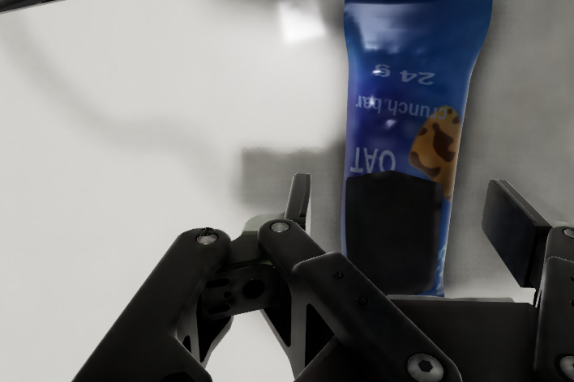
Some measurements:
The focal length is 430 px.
Q1. What is the depth gap between the gripper fingertips and pixel (101, 303), along the approach direction only? No need to be exact. Reply in plain English.
A1. Looks like 1 cm.

Q2. Is it a move to the right to line the TCP up with pixel (101, 303)? True or false?
A2. false

Q3. to reach pixel (563, 20) do the jaws go right? True or false?
A3. true

